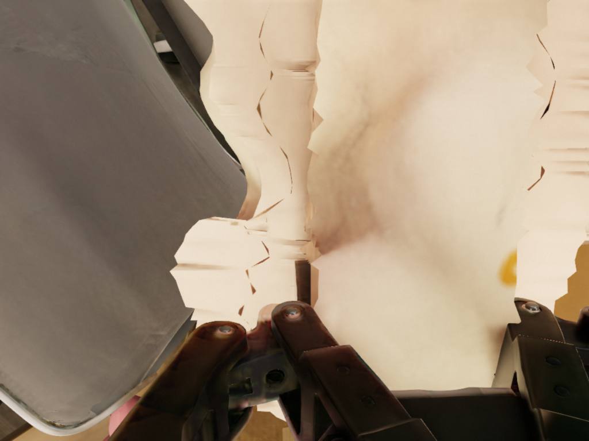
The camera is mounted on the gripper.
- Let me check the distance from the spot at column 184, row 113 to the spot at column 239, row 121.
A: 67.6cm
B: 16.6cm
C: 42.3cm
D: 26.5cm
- C
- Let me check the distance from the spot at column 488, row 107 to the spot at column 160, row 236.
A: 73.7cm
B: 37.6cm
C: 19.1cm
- B
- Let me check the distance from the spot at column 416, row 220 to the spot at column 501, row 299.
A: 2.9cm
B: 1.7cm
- A
